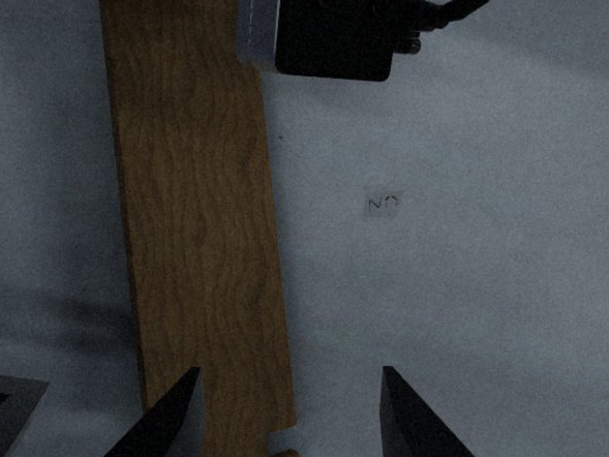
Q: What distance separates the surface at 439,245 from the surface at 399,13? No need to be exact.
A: 15 cm
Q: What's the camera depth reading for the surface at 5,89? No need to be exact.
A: 28 cm
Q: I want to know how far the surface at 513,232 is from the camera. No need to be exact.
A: 33 cm
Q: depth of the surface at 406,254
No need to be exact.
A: 32 cm
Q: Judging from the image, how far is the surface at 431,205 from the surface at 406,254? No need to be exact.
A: 3 cm
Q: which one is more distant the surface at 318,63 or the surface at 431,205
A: the surface at 431,205
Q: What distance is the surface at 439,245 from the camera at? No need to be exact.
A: 32 cm
